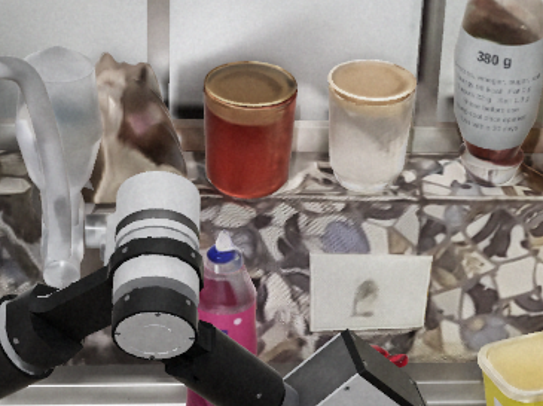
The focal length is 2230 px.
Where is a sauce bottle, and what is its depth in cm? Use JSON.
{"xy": [508, 88], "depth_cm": 203.4}
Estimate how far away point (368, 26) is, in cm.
208.8
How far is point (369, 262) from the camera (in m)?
2.116
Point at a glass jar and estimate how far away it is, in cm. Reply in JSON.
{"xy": [377, 91], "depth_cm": 203.2}
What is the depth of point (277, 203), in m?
2.075
